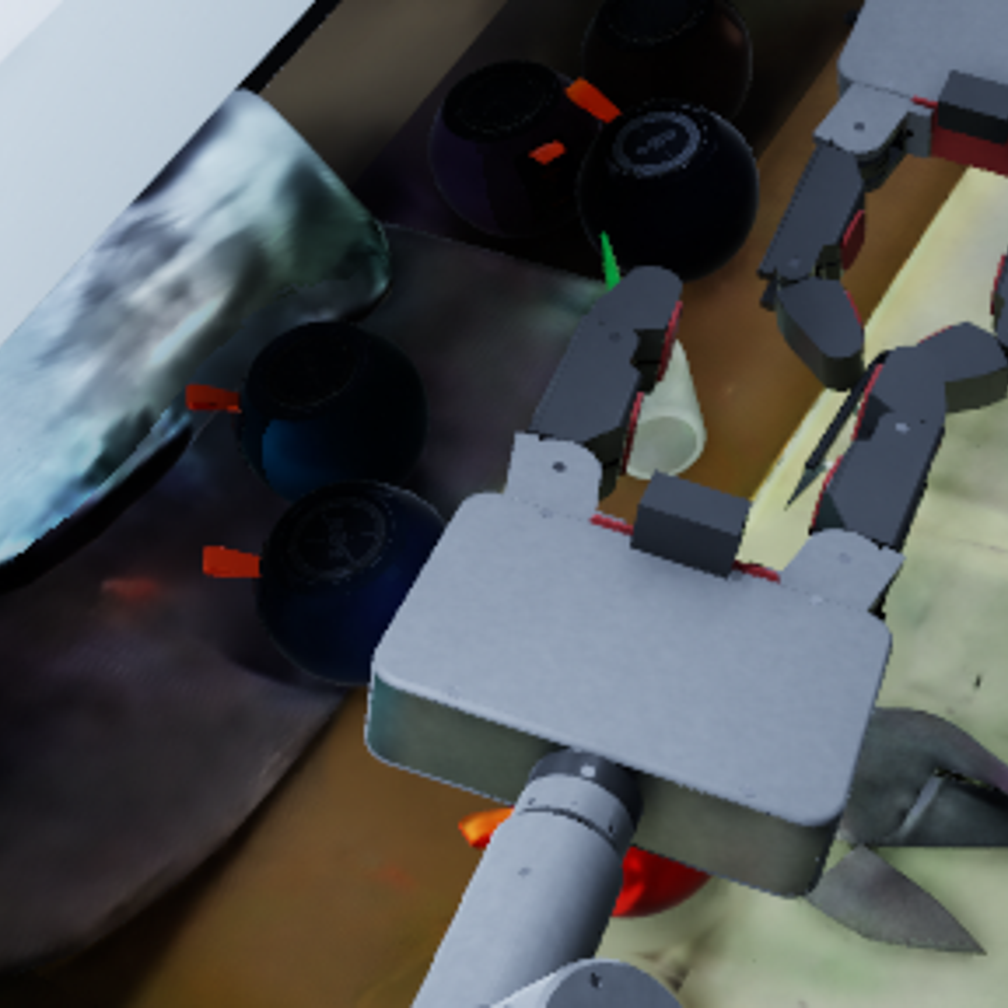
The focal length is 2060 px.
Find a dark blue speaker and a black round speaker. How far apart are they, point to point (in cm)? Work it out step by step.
Dark blue speaker: at (292, 414), depth ~ 135.6 cm
Black round speaker: at (673, 162), depth ~ 143.9 cm
Difference across the image ~ 30.9 cm
Depth difference = 143.9 - 135.6 = 8.3 cm
Straight-line distance = sqrt(difference across the image**2 + depth difference**2) = sqrt(30.9**2 + 8.3**2) = 32.0 cm
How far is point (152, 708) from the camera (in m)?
1.353
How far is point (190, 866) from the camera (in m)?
1.258
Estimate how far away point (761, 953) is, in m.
1.171
